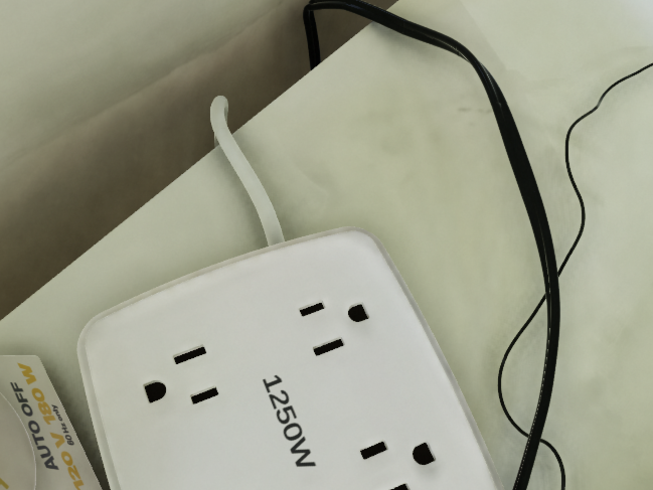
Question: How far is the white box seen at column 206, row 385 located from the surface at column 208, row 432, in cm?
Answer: About 1.3 centimeters.

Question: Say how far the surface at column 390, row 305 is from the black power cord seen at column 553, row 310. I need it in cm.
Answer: About 5.2 centimeters.

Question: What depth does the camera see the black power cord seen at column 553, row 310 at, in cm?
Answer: About 23.2 centimeters.

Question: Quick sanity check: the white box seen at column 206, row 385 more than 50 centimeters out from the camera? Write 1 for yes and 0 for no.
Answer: 0

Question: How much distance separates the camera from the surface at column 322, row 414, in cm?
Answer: About 20.9 centimeters.

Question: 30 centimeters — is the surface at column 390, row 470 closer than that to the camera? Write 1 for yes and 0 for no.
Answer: 1

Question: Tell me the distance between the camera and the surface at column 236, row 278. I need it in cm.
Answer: About 22.4 centimeters.

